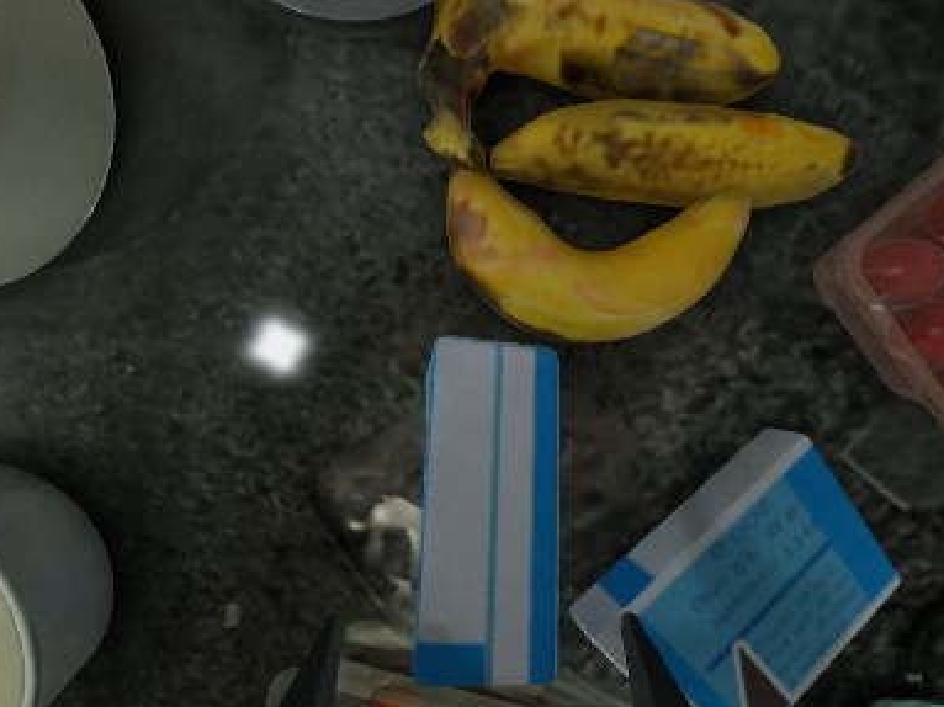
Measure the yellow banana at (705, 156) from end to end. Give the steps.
Actual span ≈ 12.9 cm
Opposite edges: (505, 139), (852, 170)
Span in pixels = √((852 − 505)² + (170 − 139)²) = 348 px
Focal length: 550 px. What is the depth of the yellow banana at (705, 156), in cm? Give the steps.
Distance from the camera = focal length × actual span / span in pixels = 550 × 12.9 / 348 = 20.4 cm
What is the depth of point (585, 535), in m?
0.250
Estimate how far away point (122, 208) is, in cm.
23.0
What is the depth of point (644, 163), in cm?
19.5
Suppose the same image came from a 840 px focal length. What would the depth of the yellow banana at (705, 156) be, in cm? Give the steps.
Distance from the camera = focal length × actual span / span in pixels = 840 × 12.9 / 348 = 31.1 cm
